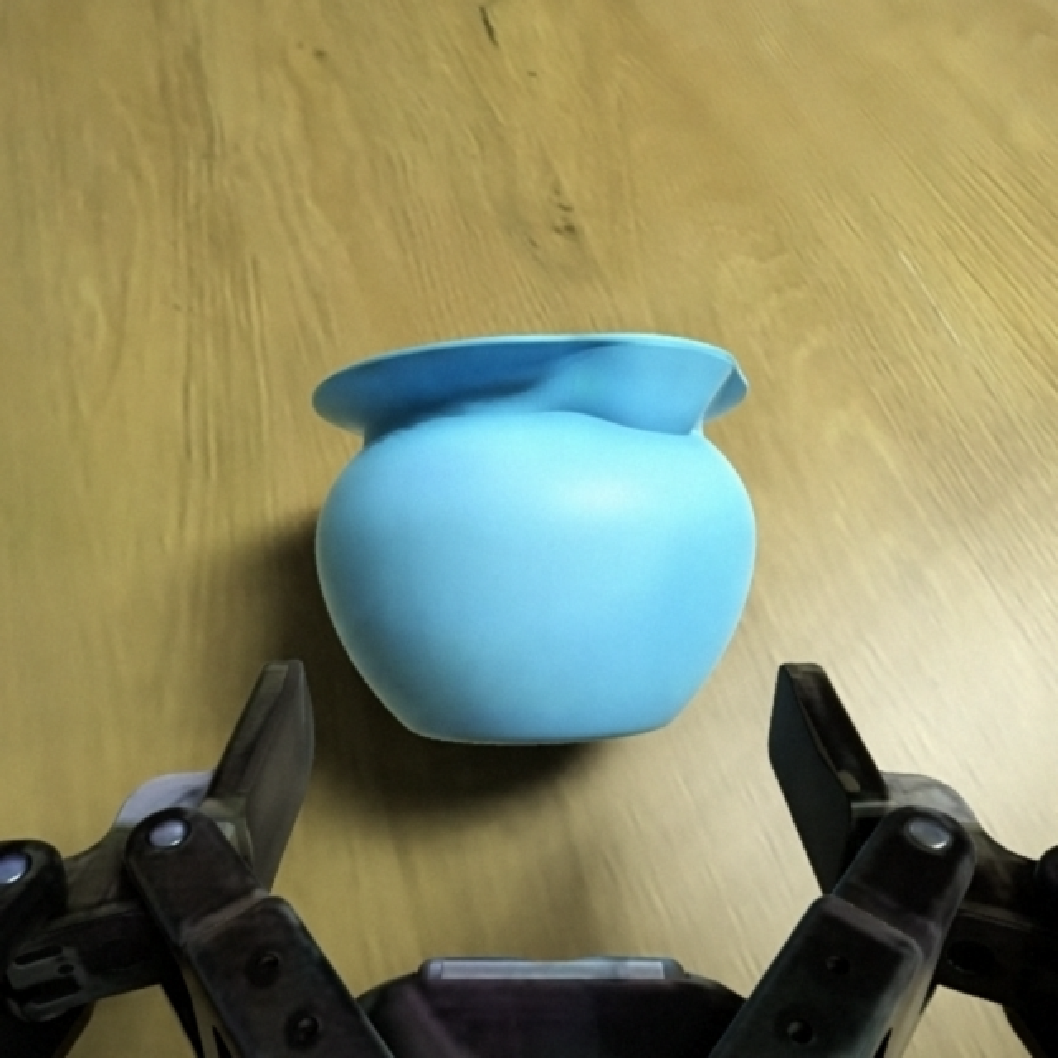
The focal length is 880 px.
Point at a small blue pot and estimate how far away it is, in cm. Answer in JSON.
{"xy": [619, 597], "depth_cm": 15.9}
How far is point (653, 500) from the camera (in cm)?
16.1
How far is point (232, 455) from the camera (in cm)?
27.1
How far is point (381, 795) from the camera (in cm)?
22.8
